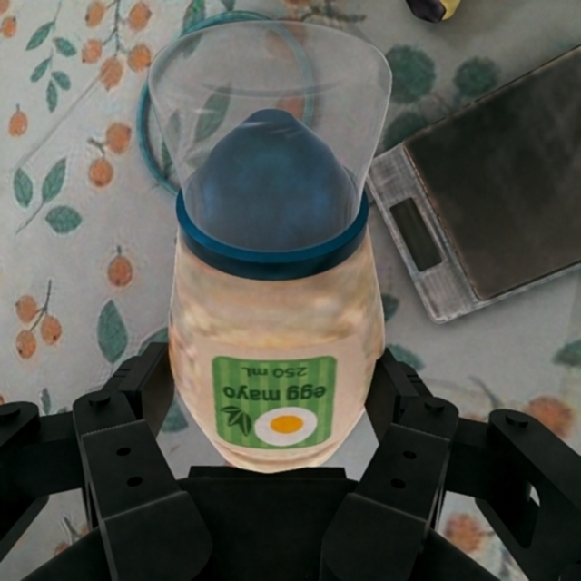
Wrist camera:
**Question:** How far off are the gripper fingertips from the blue ring near [169, 188], in meters? Reply in plain English.
**Answer:** Distance from the fingertips to the blue ring near [169, 188]: 0.192 meters.

